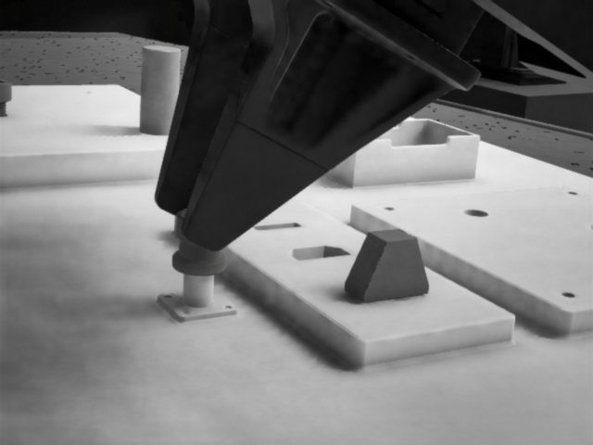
- the dark grey tapered block @ <381, 268> depth (from camera) (centimetres): 26.3
- the grey peg @ <153, 82> depth (from camera) (centimetres): 41.5
- the point at <50, 305> depth (from camera) (centimetres): 26.7
- the point at <546, 4> depth (from camera) (centimetres): 17.6
- the point at <288, 280> depth (from camera) (centimetres): 27.7
